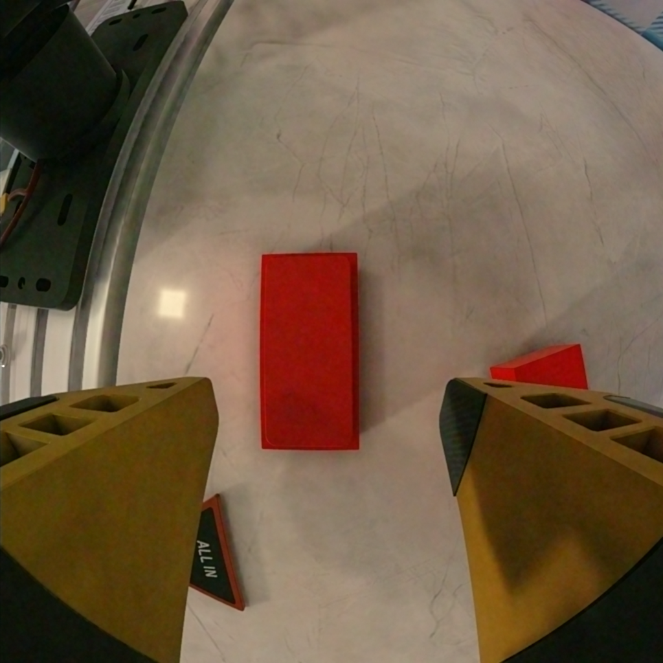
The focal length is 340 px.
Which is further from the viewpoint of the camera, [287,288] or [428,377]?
[428,377]

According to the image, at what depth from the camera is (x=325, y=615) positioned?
117mm

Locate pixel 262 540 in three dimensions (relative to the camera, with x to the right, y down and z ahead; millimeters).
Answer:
(-28, 85, 120)

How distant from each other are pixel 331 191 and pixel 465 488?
0.12 metres

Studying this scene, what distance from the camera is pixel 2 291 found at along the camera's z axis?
0.11 meters

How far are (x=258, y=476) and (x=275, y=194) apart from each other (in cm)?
11.2

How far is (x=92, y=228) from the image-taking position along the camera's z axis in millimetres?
122

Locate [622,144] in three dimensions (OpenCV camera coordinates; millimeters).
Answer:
(180, -116, 135)

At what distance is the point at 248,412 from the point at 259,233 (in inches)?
2.73

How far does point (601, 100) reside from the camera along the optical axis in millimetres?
137

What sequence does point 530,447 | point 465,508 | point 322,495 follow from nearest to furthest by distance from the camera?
1. point 530,447
2. point 465,508
3. point 322,495

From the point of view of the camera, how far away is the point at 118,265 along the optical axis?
0.13 metres

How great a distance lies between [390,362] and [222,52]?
0.610ft

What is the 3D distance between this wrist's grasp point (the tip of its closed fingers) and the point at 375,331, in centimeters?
5.4

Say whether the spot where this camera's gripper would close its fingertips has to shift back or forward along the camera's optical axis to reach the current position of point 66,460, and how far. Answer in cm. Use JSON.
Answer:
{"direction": "back", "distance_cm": 5.0}

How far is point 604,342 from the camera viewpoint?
125 millimetres

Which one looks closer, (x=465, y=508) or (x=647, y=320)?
(x=465, y=508)

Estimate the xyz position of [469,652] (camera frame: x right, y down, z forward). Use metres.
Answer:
(0.072, 0.168, 0.113)

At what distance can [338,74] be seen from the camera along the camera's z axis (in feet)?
0.45

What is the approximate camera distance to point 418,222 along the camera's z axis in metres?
0.13

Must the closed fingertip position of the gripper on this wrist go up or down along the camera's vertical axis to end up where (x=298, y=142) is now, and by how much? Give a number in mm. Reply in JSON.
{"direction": "up", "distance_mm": 99}

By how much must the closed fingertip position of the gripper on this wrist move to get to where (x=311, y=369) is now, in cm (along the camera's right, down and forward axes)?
(-0.5, -0.5, 2.3)

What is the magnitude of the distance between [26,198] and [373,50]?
0.620ft

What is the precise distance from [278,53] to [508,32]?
0.15 meters

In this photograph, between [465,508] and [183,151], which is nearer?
[465,508]

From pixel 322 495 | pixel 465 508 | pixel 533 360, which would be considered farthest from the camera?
pixel 322 495

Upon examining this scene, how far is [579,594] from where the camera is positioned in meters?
0.02
